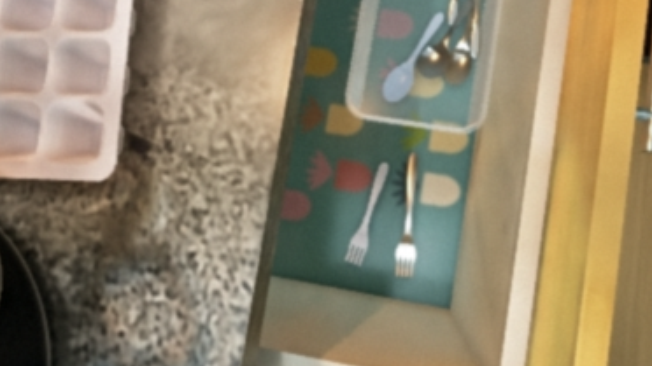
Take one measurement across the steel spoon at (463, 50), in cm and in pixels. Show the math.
Actual span ~ 11.4 cm
Opposite edges: (454, 85), (474, 10)
Span in pixels = sqrt((474 - 454)**2 + (85 - 10)**2) = 78 px
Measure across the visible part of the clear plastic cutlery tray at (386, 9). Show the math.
Actual span ~ 18.5 cm
Opposite edges: (359, 16), (497, 36)
Span in pixels = sqrt((497 - 359)**2 + (36 - 16)**2) = 139 px
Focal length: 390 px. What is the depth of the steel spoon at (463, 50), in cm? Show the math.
Depth = focal length * actual span / span in pixels = 390 * 11.4 / 78 = 57.0 cm
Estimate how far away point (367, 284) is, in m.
0.548
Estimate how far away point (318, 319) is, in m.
0.407
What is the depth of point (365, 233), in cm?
54.8
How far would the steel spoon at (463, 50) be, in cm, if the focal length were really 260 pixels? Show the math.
Depth = focal length * actual span / span in pixels = 260 * 11.4 / 78 = 38.0 cm
